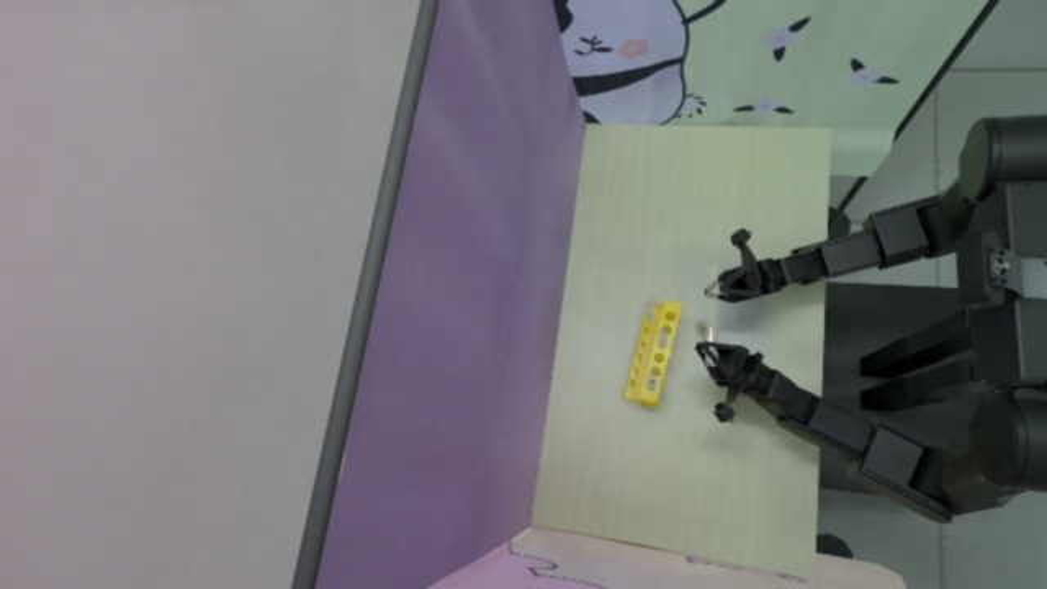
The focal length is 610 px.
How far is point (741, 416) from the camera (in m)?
1.363
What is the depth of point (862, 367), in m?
1.745
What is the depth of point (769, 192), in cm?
147.6
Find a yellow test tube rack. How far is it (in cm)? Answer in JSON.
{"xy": [638, 372], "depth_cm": 142.0}
